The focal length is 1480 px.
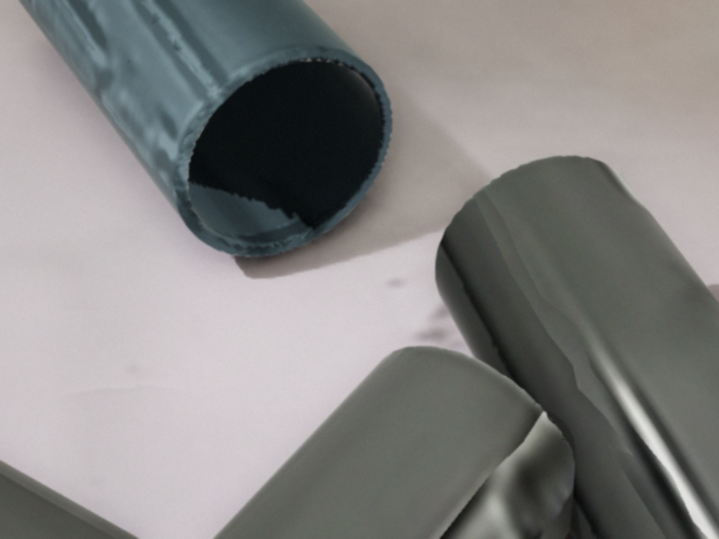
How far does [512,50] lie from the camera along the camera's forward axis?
0.276m

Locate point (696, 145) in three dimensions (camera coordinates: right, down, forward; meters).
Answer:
(0.058, -0.021, 0.252)

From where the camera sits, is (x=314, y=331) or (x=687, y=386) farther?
(x=314, y=331)

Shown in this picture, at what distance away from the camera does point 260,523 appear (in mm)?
159

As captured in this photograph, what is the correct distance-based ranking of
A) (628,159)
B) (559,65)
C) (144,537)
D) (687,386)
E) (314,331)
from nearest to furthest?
(687,386)
(144,537)
(314,331)
(628,159)
(559,65)

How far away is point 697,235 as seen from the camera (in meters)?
0.235

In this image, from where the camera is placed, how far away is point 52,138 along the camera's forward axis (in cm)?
26.2

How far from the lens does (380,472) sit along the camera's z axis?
0.161 metres

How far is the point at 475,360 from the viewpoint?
173mm

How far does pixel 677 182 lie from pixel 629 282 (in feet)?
0.225

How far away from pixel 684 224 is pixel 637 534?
0.087 metres

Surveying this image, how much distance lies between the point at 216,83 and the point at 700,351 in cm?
8.1

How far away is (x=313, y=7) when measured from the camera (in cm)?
29.0

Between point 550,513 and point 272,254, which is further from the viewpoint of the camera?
point 272,254

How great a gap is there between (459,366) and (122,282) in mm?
79

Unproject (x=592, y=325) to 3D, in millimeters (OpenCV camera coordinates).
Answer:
(28, 7, 178)

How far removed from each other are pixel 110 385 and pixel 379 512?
0.234ft

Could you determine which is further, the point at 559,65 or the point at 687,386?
the point at 559,65

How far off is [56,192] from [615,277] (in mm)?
108

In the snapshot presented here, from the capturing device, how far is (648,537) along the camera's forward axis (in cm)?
16.1

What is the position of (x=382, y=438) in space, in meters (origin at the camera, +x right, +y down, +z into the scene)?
(0.003, 0.019, 0.165)

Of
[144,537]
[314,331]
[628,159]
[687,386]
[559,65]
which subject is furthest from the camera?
[559,65]

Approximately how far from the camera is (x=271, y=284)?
23.1 centimetres
